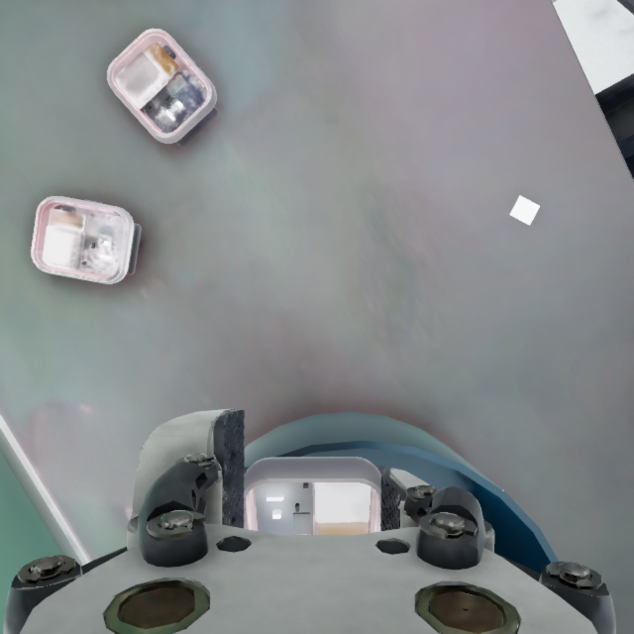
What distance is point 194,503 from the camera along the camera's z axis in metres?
0.090

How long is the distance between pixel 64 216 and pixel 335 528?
0.632 ft

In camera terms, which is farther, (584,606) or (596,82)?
(596,82)

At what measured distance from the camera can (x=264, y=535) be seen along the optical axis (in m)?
0.083

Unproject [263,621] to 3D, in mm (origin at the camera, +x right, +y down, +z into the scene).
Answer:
(-7, 37, 59)

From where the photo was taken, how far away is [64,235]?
0.787 ft

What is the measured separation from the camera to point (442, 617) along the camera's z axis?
60 millimetres

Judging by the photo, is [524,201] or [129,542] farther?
[524,201]

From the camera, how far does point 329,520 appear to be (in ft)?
0.526

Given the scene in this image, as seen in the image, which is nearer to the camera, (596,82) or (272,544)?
(272,544)

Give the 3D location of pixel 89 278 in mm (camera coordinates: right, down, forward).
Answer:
(-111, -19, 238)

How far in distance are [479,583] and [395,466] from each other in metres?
0.194

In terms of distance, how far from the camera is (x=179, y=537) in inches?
2.90

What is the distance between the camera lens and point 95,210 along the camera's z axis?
24.2 centimetres

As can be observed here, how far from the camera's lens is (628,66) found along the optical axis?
656mm

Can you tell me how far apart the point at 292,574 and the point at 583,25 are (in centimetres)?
82.7

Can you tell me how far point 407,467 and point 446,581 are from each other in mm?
195
